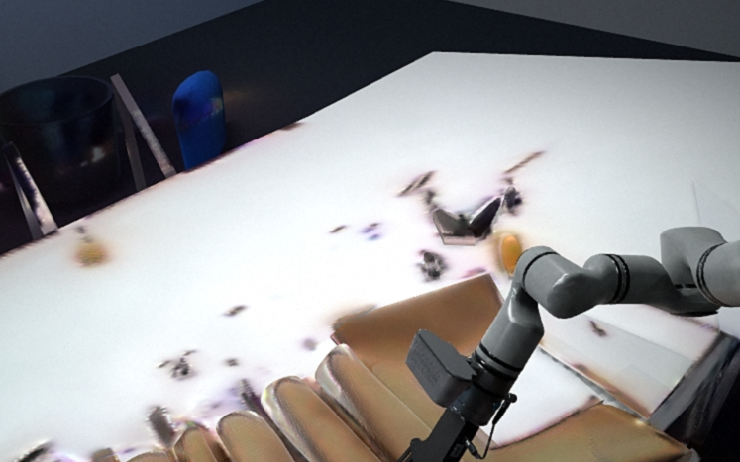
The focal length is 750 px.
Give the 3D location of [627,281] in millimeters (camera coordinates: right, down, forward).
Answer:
(293, 58, 859)

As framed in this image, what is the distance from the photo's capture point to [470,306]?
143.7 cm

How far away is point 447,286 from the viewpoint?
4.801 ft

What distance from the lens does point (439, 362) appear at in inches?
31.57

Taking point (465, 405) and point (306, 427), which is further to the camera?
point (306, 427)

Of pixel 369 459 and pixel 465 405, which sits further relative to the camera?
pixel 369 459

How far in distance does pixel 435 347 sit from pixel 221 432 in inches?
18.06

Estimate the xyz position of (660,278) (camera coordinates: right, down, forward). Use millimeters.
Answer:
(338, 55, 878)

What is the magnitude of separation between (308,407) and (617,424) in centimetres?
49.3

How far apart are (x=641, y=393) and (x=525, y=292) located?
51.6 cm

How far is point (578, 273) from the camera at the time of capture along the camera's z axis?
808mm

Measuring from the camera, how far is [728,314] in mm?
1421

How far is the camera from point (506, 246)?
1.575 meters

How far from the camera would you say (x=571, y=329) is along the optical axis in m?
1.398

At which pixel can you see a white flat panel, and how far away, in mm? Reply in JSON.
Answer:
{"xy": [610, 347], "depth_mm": 1357}

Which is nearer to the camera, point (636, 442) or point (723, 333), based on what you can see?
point (636, 442)

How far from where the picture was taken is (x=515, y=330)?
842 millimetres

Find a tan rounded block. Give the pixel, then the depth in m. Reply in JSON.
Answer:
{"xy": [371, 405], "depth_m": 1.174}
